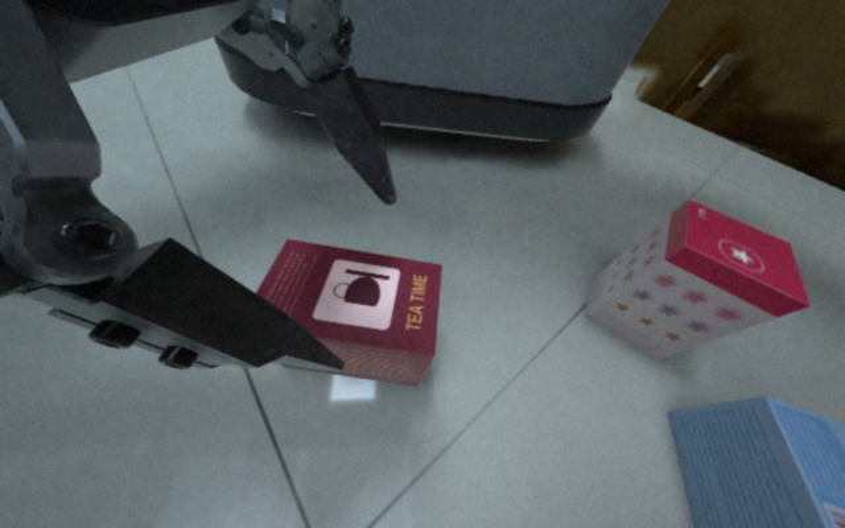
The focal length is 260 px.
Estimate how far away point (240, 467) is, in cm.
15.9
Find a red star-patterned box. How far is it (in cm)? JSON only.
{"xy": [699, 259], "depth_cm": 16.9}
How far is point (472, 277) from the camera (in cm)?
26.8
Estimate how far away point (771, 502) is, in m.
0.140
